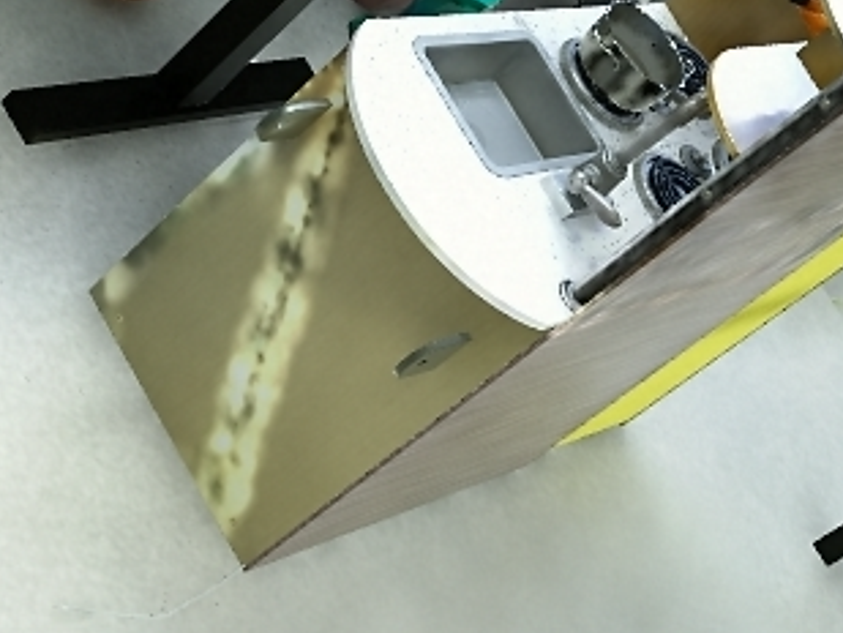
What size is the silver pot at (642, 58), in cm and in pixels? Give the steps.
True size ~ 11.9 cm
Edge pixels: (595, 23), (666, 95)
Apparent size = sqrt((666 - 595)**2 + (95 - 23)**2) = 101 px
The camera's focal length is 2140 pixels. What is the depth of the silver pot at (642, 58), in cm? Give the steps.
Distance = focal length * true size / apparent size = 2140 * 11.9 / 101 = 252.1 cm
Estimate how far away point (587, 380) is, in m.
2.642
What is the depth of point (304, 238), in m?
2.412
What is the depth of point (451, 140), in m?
2.265
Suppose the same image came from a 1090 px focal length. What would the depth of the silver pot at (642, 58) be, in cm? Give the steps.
Distance = focal length * true size / apparent size = 1090 * 11.9 / 101 = 128.4 cm
